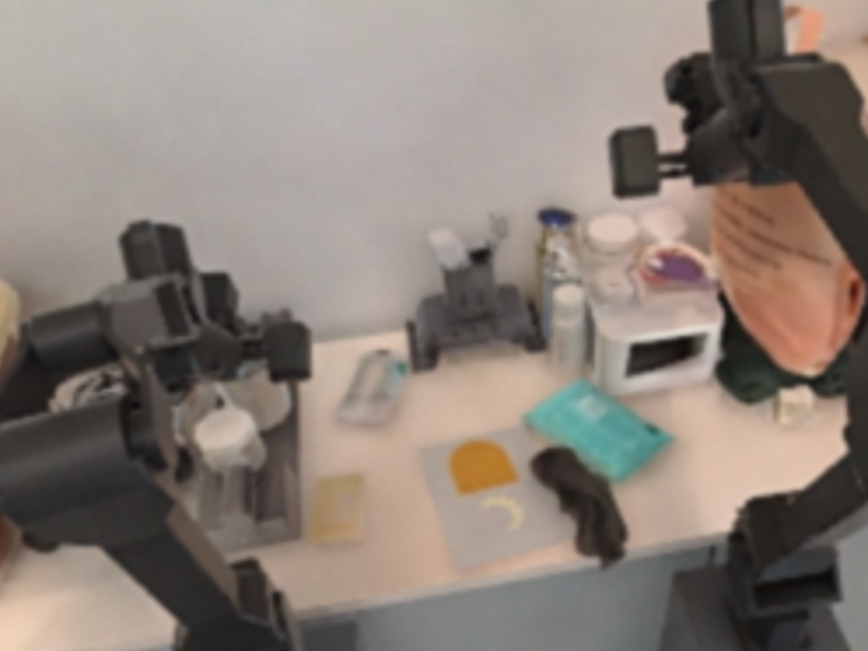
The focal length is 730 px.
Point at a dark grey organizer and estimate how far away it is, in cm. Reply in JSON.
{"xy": [505, 323], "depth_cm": 94.8}
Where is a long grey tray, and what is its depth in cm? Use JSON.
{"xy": [267, 491], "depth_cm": 77.8}
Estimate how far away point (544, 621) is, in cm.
86.5
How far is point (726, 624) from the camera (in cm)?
70.8
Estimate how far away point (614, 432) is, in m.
0.861
